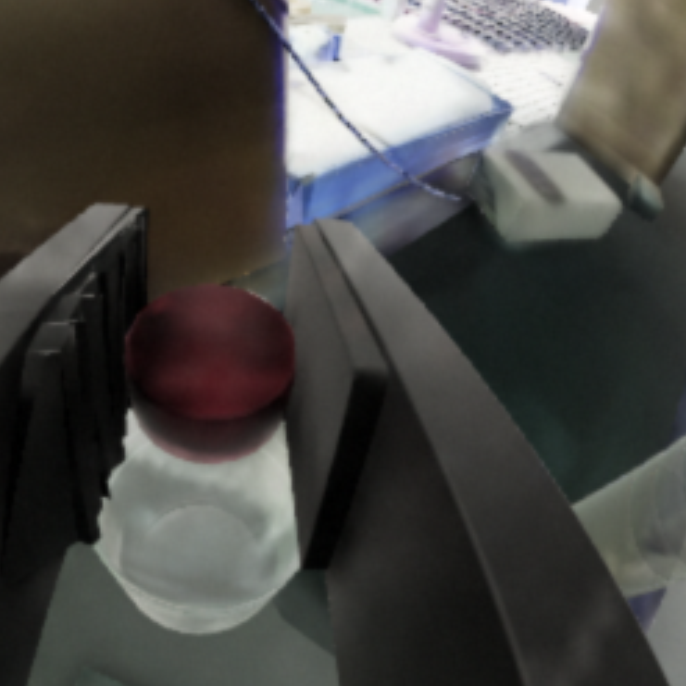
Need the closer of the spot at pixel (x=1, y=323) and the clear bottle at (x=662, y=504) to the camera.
the spot at pixel (x=1, y=323)
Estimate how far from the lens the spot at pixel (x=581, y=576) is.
23 millimetres
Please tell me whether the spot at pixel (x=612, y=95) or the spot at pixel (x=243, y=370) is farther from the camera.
the spot at pixel (x=612, y=95)
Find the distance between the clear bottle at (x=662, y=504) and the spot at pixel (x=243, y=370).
201 millimetres
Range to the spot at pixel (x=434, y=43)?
685 millimetres
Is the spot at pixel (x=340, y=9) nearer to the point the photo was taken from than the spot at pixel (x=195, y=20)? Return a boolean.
false
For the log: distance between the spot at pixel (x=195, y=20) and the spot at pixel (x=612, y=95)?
668 millimetres
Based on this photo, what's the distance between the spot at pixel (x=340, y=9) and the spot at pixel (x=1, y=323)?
1006 millimetres
